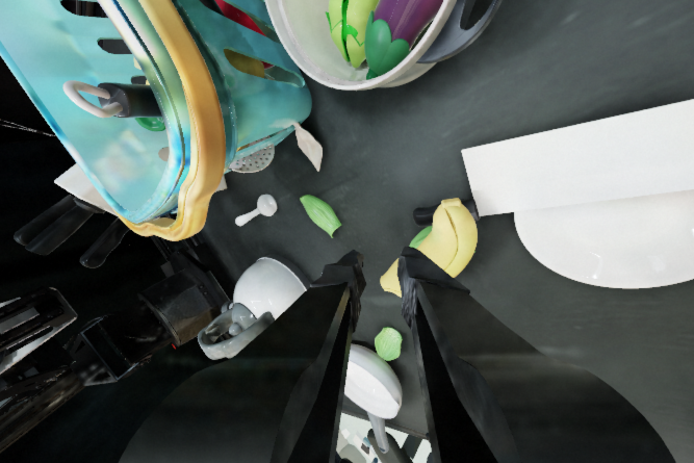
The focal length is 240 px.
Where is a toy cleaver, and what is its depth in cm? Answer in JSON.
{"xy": [647, 162], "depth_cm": 11.6}
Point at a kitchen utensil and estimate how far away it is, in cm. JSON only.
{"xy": [129, 102], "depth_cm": 8.9}
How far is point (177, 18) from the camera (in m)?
0.094
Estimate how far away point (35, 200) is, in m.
0.448
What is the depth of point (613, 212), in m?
0.140
